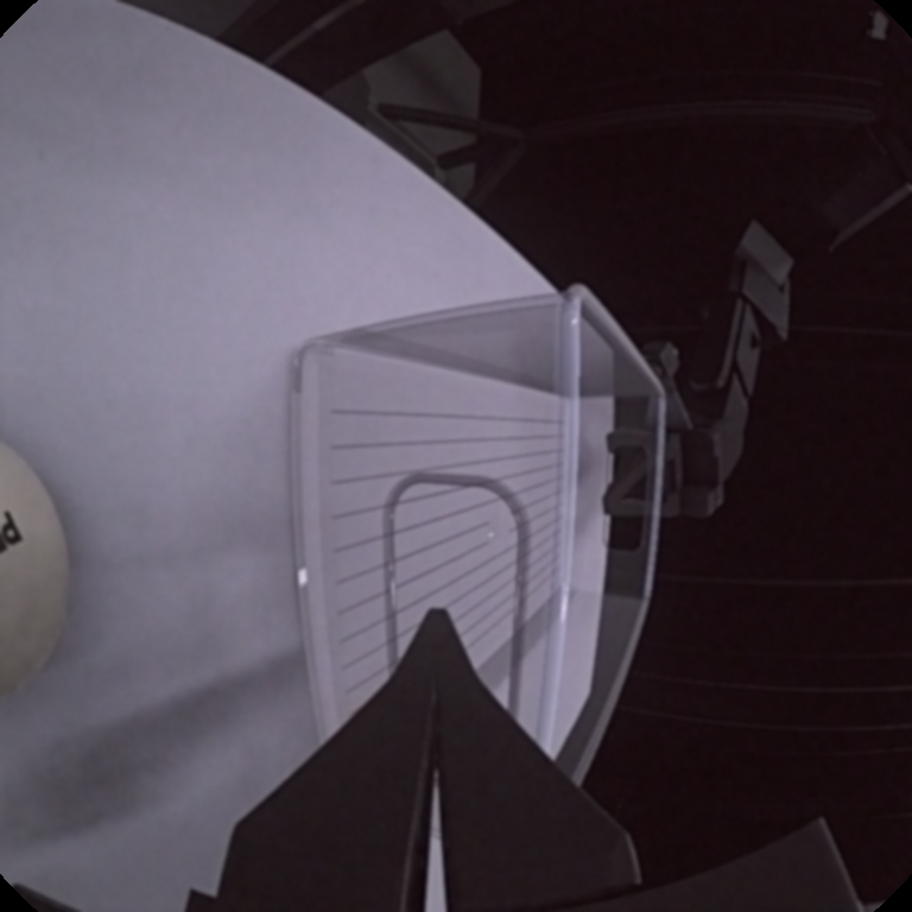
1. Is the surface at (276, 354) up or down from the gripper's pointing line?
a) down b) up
b
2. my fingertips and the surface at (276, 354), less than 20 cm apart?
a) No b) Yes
b
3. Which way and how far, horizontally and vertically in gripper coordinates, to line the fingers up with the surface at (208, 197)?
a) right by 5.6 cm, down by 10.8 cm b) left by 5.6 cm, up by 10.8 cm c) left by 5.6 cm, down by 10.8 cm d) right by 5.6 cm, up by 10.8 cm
b
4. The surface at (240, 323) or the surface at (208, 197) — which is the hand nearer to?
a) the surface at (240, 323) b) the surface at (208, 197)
a
